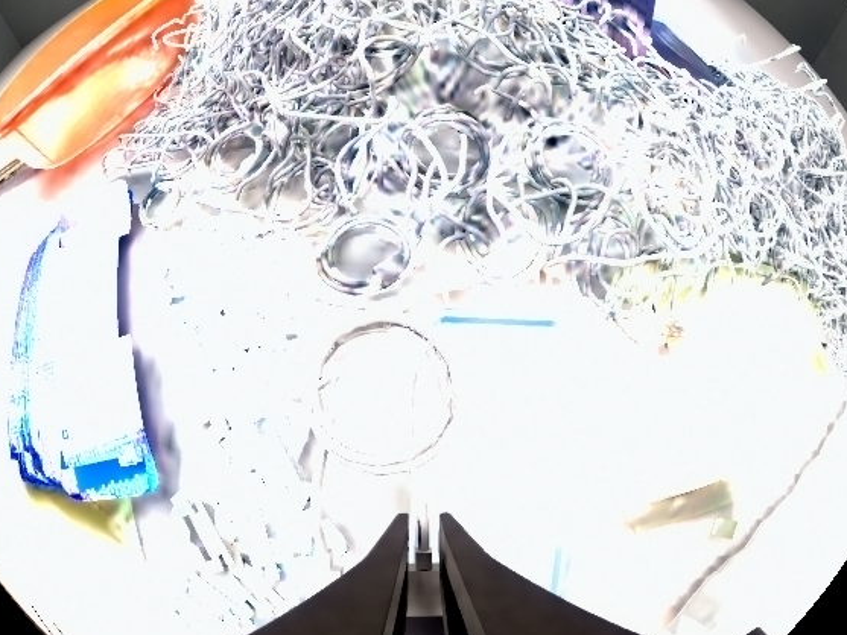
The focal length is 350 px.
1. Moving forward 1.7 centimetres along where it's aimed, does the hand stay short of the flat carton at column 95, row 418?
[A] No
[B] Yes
[B]
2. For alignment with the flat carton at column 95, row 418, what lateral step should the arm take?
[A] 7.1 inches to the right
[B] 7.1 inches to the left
[B]
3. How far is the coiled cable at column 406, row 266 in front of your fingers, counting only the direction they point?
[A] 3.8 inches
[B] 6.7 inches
[A]
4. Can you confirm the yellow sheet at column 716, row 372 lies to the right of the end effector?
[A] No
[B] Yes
[B]
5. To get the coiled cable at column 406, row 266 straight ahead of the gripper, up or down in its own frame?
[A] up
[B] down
[A]
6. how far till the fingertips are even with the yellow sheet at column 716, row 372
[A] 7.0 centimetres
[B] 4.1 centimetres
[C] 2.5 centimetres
[A]
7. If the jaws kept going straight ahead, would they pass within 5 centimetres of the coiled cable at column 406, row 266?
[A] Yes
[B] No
[B]
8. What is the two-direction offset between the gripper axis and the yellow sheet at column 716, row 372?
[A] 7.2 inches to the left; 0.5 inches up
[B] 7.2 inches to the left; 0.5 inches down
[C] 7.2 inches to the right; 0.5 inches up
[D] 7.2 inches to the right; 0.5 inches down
[C]
